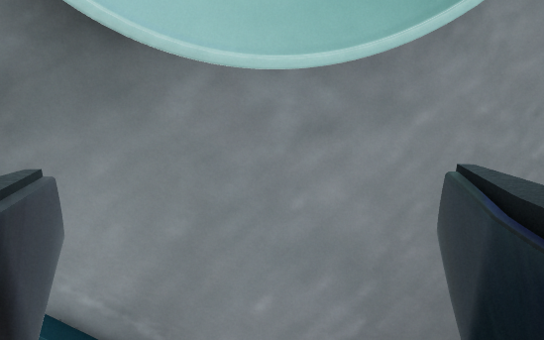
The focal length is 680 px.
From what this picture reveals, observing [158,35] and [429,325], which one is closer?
[158,35]

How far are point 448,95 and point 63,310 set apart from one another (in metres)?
0.134

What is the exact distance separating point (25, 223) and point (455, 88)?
0.522 feet

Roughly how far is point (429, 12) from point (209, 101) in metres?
0.078

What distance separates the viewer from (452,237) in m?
0.071

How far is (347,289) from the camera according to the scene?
0.233 m

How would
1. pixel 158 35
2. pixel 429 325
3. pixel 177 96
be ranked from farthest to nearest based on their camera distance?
1. pixel 429 325
2. pixel 177 96
3. pixel 158 35

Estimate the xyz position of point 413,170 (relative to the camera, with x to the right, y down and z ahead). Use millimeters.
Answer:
(44, 0, 213)

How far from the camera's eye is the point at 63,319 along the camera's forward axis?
213 millimetres

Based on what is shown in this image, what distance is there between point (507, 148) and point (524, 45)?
34mm

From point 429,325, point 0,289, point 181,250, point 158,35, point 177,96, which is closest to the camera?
point 0,289

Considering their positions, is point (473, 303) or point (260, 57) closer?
point (473, 303)

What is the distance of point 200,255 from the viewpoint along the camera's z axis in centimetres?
21.2

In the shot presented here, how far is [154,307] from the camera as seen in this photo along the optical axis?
0.718 ft

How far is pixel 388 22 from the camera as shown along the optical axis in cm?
12.5

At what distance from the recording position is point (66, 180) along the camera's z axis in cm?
18.9

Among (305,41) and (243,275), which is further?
(243,275)

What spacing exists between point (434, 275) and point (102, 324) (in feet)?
0.368

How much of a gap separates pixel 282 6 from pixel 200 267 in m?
0.105

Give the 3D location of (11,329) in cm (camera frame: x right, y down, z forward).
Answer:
(-2.4, 1.4, 6.2)

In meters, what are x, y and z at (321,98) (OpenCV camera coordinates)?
(0.014, -0.020, 0.193)

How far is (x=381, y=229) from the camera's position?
223 mm

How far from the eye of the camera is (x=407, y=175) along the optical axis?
0.214 metres
